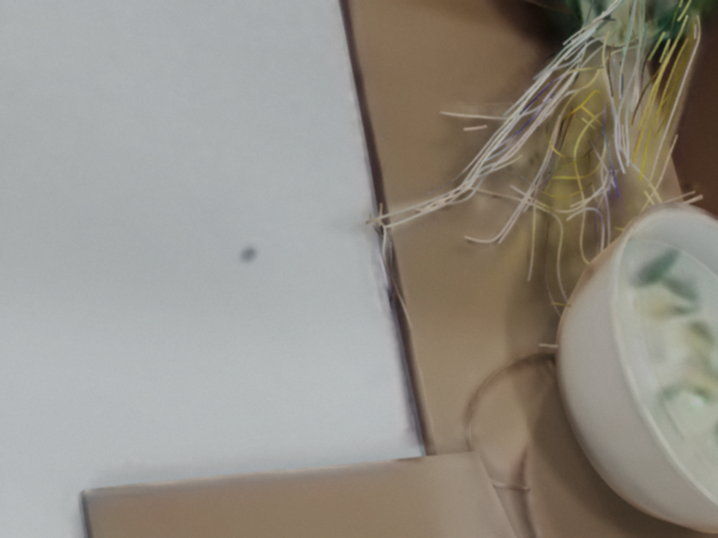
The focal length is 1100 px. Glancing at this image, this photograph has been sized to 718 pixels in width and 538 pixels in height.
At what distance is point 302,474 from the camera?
0.319 m

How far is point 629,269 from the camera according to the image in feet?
1.332

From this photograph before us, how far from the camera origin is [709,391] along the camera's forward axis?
0.392m

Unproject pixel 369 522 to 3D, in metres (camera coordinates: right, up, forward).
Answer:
(0.003, -0.075, 0.323)

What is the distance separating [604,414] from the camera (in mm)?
364

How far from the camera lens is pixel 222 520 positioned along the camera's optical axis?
0.301 metres

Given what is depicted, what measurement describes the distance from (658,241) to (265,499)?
200 millimetres

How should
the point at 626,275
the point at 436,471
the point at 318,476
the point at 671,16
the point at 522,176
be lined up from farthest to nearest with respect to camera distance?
the point at 671,16, the point at 522,176, the point at 626,275, the point at 436,471, the point at 318,476

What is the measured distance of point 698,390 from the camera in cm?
38.9

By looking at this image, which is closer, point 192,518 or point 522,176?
point 192,518

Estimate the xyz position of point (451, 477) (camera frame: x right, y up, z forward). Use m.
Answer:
(0.029, -0.066, 0.345)

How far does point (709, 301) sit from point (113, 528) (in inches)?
9.81

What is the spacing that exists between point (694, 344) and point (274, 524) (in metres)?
0.178

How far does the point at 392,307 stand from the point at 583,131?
0.482ft

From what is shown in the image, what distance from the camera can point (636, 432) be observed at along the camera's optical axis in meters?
0.354

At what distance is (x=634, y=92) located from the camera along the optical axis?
0.461 meters

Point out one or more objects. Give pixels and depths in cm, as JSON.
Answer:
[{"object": "white bowl", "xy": [618, 435], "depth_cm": 36.1}]

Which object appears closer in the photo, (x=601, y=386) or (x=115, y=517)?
(x=115, y=517)
